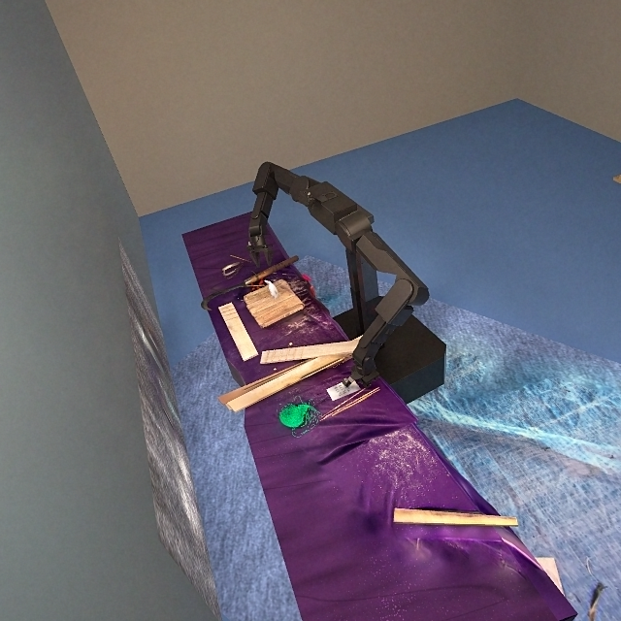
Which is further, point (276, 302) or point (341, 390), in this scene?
point (276, 302)

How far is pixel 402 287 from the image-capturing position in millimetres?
1823

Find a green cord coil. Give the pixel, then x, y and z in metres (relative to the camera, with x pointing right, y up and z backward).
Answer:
[291, 414], at (-0.073, -0.404, -2.032)

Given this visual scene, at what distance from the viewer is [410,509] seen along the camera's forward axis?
1.685 meters

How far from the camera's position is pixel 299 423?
199.1cm

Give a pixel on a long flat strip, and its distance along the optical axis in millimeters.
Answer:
(224, 399), 2180 millimeters

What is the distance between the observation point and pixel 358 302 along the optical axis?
2606 millimetres

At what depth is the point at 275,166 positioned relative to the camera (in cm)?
255.2

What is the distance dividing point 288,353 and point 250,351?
18.5 centimetres

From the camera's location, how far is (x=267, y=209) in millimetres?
2535

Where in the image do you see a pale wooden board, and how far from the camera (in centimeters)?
(279, 353), 231.3 centimeters

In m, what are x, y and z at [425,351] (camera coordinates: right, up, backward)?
(0.585, -0.210, -2.669)

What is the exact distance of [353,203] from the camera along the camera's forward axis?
2090 millimetres

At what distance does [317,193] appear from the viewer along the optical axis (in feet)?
7.210

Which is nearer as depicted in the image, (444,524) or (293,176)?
(444,524)

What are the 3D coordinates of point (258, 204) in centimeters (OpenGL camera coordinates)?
(-24.9, 50.9, -251.4)

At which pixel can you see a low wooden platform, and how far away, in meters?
(265, 303), 2.505 meters

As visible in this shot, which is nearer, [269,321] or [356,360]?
[356,360]

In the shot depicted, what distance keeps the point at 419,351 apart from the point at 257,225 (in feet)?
3.382

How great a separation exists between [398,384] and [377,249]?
88.9 centimetres

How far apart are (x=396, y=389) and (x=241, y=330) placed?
81.3 cm
